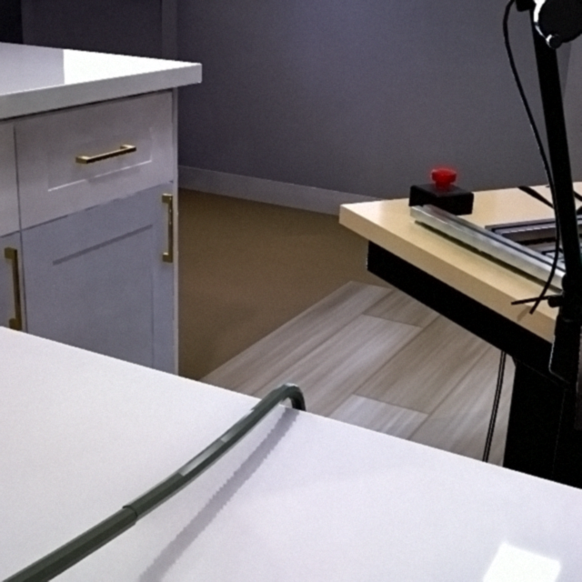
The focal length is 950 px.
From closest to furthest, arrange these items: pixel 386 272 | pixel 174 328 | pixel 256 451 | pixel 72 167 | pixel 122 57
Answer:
1. pixel 256 451
2. pixel 386 272
3. pixel 72 167
4. pixel 122 57
5. pixel 174 328

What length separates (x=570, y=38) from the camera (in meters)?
0.72

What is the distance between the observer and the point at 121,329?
1978 millimetres

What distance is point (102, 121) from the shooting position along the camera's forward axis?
5.855 ft

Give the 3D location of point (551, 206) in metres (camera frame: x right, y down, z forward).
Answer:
(0.455, -0.147, 1.654)

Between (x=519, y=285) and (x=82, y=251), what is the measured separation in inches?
35.19

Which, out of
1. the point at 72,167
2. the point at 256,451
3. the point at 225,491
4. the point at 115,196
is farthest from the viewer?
the point at 115,196

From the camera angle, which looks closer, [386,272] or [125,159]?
[386,272]

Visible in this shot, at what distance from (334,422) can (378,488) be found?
6.6cm

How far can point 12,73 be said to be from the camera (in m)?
1.70

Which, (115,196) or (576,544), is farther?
(115,196)

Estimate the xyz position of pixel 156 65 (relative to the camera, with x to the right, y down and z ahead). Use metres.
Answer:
(-0.266, -0.446, 1.880)

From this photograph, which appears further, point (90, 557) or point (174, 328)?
point (174, 328)

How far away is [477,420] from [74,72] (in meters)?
1.38

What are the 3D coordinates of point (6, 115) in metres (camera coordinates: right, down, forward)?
(-0.447, -0.277, 1.491)

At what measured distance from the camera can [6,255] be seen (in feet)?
5.32

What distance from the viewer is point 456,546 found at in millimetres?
398

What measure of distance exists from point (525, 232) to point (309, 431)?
0.97m

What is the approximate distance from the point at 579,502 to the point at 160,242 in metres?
1.66

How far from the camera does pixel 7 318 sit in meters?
1.66

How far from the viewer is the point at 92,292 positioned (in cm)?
186.7

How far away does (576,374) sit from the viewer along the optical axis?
3.724 ft

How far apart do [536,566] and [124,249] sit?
5.308 feet
